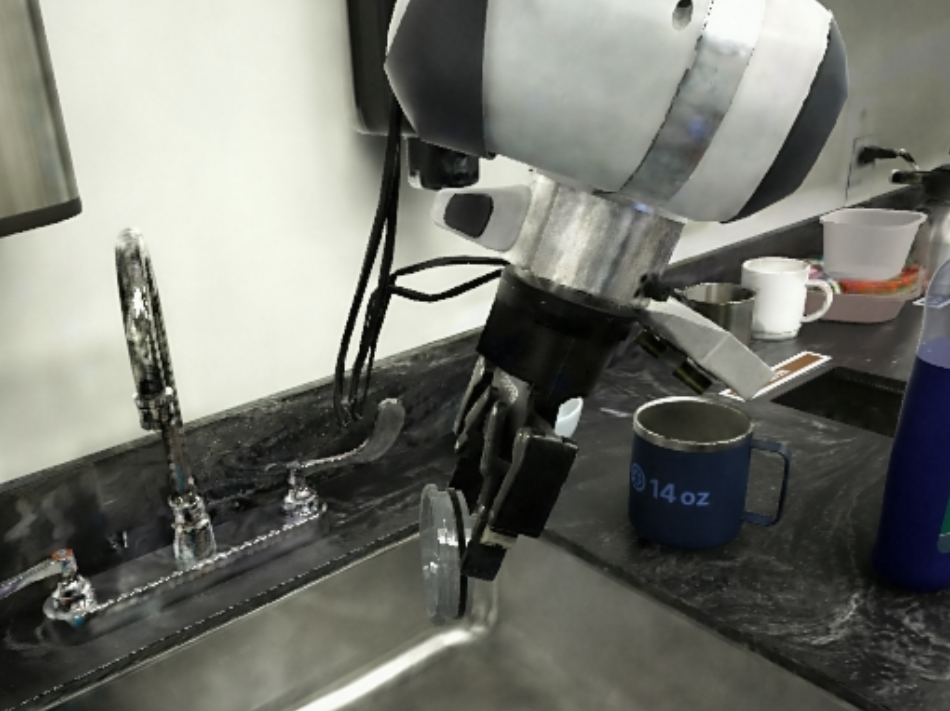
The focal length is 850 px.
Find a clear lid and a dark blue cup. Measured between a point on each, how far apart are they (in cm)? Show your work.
Clear lid: pixel (447, 546), depth ≈ 49.8 cm
Dark blue cup: pixel (695, 481), depth ≈ 64.5 cm
Difference across the image ≈ 20.5 cm
Depth difference = 64.5 - 49.8 = 14.7 cm
Total distance = sqrt(difference across the image^2 + depth difference^2) = sqrt(20.5^2 + 14.7^2) = 25.2 cm
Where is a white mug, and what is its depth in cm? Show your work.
Position in the image: (772, 308)
Edges: (787, 259), (787, 340)
Size in pixels = 340 - 259 = 81 px
Physical size ≈ 11.1 cm
Depth = focal length * physical size / size in pixels = 850 * 11.1 / 81 = 116.5 cm
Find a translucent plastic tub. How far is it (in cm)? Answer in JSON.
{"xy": [872, 255], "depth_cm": 109.4}
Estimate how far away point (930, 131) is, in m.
1.38
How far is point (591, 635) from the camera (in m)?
0.71
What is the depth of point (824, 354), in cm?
103.3
